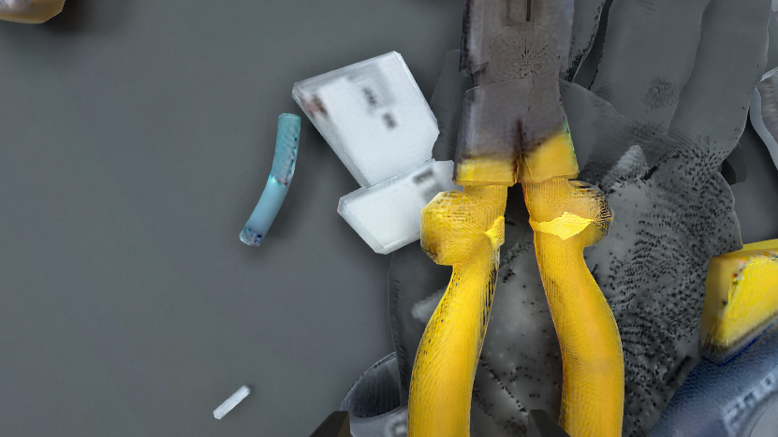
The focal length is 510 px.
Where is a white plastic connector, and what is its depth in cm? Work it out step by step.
Position in the image: (350, 103)
Edges: (347, 66), (416, 239)
Apparent span = √((416 − 347)² + (239 − 66)²) = 186 px
Physical span ≈ 4.9 cm
Depth = focal length × physical span ÷ apparent span = 510 × 4.9 ÷ 186 = 13.4 cm
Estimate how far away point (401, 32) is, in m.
0.15
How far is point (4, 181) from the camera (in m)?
0.13
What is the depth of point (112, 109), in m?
0.13
